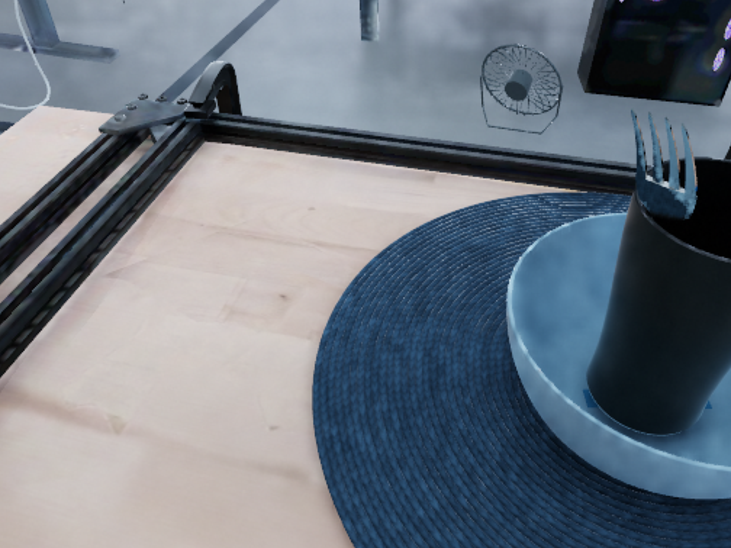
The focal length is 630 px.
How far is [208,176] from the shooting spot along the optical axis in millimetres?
536

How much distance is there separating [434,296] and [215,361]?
0.483ft

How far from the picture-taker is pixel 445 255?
0.449 metres

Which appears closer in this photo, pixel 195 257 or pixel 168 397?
pixel 168 397

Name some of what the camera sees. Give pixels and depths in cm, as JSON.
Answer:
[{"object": "fork", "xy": [676, 200], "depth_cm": 24.8}]

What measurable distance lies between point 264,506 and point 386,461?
0.066 meters

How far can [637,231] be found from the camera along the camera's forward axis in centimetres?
27.0

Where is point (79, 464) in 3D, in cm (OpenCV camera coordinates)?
(-15.3, 10.2, 33.6)

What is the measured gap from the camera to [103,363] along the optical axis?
387 millimetres

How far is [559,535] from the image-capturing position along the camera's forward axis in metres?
0.300

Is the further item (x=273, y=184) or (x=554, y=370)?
(x=273, y=184)

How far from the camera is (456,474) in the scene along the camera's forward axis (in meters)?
0.324

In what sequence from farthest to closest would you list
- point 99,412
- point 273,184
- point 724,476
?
1. point 273,184
2. point 99,412
3. point 724,476

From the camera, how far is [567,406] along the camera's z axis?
0.277m

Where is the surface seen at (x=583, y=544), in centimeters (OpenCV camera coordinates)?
(10.3, 12.7, 29.7)

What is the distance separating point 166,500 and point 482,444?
16.6 centimetres

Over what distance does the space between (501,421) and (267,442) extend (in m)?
0.129

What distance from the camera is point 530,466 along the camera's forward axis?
32.7 cm
